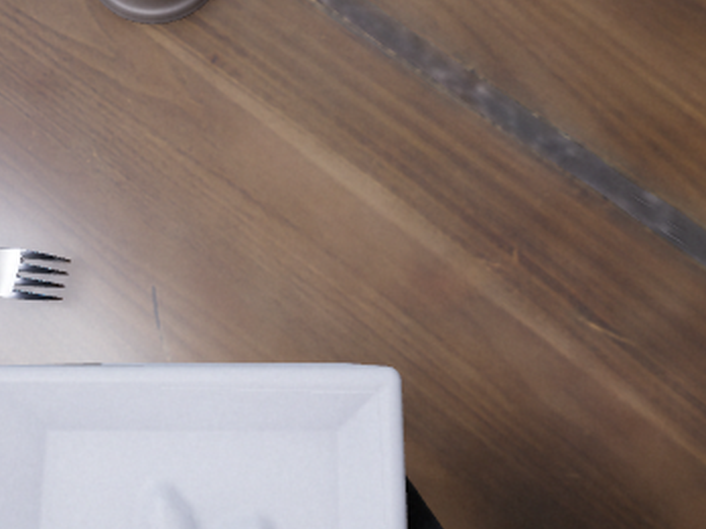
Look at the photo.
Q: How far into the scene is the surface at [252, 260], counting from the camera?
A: Looks like 13.2 in.
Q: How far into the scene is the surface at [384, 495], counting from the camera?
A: Looks like 3.3 in.
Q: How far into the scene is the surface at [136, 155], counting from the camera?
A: Looks like 13.1 in.
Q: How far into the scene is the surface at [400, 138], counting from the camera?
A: Looks like 13.9 in.
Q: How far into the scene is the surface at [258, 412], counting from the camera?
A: Looks like 3.4 in.
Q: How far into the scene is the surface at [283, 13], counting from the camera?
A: Looks like 14.0 in.
